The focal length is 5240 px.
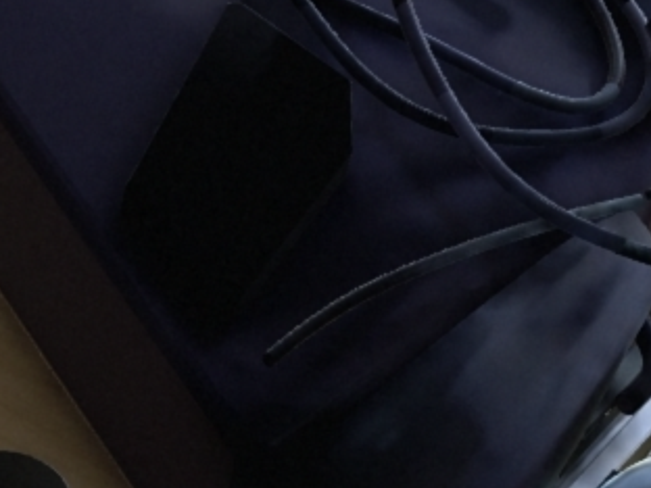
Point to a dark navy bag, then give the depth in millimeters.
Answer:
(487, 451), 2366 millimeters

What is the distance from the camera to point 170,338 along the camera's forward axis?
2.379 m

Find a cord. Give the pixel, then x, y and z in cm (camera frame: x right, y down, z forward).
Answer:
(591, 107), at (12.9, -6.6, 254.9)

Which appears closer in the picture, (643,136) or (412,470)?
(412,470)

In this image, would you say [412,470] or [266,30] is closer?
[412,470]

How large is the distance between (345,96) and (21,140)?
0.157 meters

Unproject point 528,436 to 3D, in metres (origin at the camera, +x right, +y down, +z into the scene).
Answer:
(0.092, 0.088, 2.383)

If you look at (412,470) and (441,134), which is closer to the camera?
(412,470)

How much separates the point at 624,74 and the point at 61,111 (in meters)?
0.294

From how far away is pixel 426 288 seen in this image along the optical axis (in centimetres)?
243.8

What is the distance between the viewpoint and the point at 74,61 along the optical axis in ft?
8.258

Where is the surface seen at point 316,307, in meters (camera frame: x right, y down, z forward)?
(-0.004, 0.029, 2.413)

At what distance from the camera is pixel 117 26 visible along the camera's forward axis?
254.5cm

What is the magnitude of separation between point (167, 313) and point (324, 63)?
18.7 centimetres

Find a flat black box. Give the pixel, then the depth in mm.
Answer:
(247, 184), 2436 mm

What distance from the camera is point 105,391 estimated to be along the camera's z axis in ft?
8.006

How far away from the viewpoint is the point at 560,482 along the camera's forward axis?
2.465 meters

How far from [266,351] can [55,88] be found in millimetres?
197

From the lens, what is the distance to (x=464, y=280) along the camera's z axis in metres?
2.448

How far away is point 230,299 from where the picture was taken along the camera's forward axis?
2373 mm
